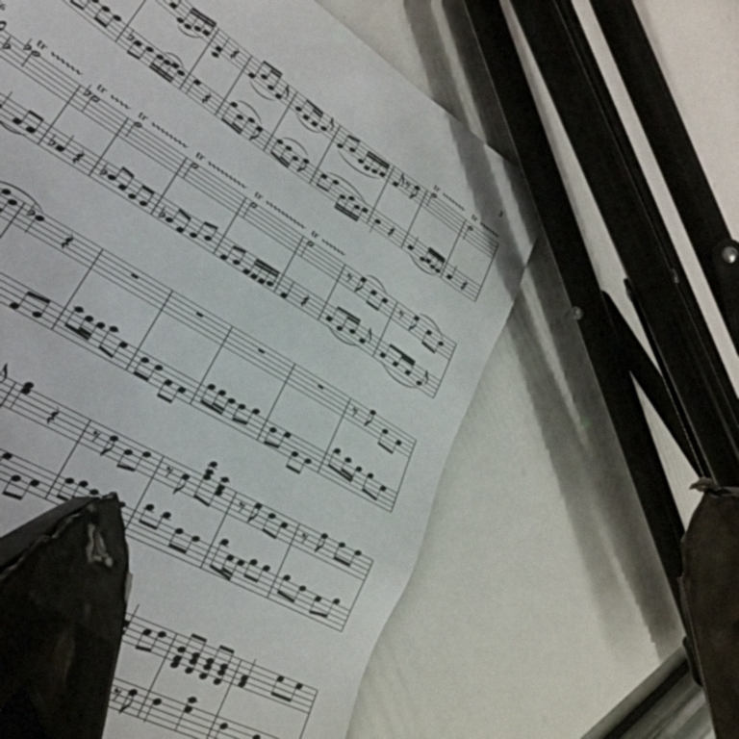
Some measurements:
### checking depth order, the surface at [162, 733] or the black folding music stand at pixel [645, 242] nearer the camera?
the surface at [162, 733]

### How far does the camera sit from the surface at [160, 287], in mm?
219 mm

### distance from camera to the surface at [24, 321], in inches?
7.9 in

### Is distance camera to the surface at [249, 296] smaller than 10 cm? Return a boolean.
false

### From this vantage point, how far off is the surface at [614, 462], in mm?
308 mm

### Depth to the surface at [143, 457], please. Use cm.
21.2 cm

